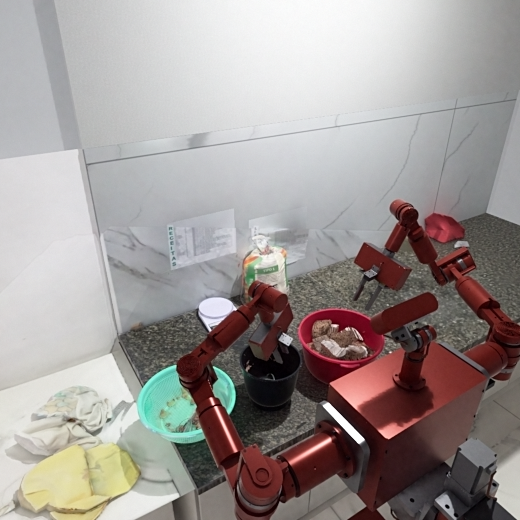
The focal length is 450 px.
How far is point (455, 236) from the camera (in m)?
2.529
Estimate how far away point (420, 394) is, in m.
0.920
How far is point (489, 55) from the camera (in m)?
2.274
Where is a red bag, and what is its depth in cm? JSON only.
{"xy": [451, 228], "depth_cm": 249.2}
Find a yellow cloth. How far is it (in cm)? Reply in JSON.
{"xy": [79, 484], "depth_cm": 125.0}
